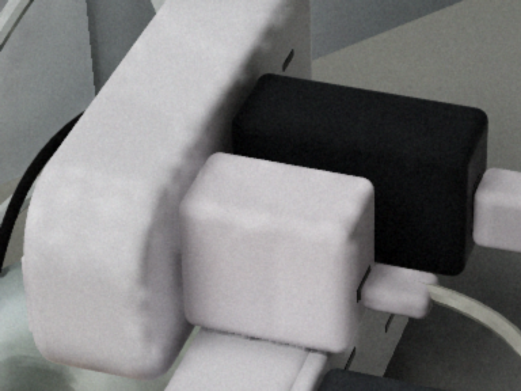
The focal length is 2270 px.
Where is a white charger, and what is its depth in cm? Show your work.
Pixel: (262, 264)
Opposite edges: (180, 235), (368, 268)
Span in the image = √((368 − 180)² + (268 − 235)²) = 191 px
Physical span ≈ 4.0 cm
Distance = focal length × physical span ÷ span in the image = 2270 × 4.0 ÷ 191 = 47.5 cm
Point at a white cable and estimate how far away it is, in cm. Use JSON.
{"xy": [491, 317], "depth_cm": 46.0}
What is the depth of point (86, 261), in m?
0.452
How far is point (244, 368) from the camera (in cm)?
47.0
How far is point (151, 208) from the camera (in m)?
0.451
